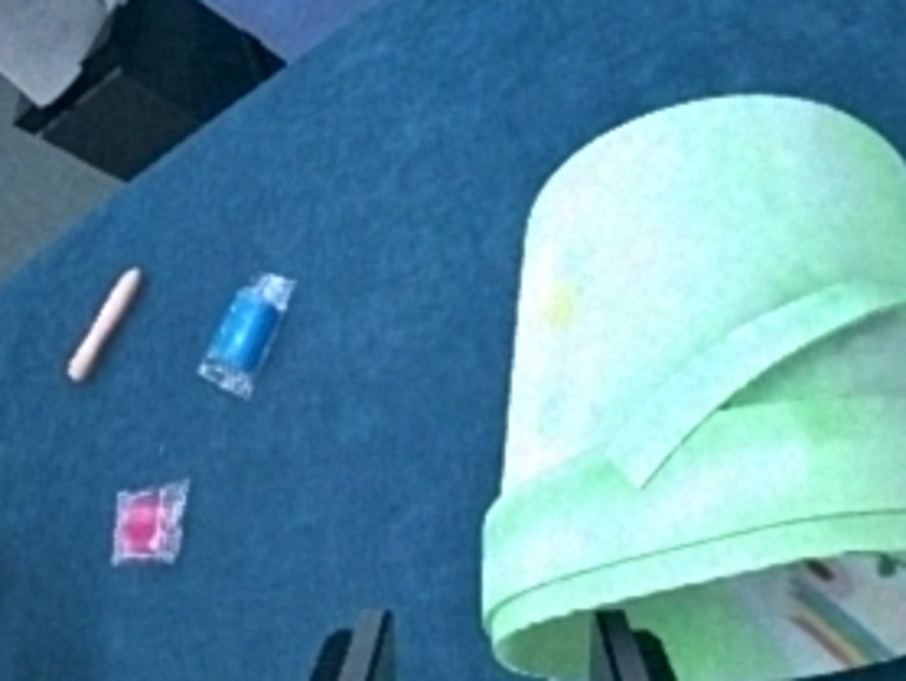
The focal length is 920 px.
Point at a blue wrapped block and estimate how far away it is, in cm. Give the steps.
Pixel: (236, 356)
Edge pixels: (222, 387), (270, 274)
Apparent size = sqrt((270 - 222)**2 + (387 - 274)**2) = 123 px
Physical size ~ 6.7 cm
Depth = focal length * physical size / apparent size = 920 * 6.7 / 123 = 50.1 cm
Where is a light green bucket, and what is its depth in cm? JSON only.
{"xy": [731, 386], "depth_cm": 16.8}
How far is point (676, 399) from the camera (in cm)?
17.1
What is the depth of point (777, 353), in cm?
17.0
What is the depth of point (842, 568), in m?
0.260
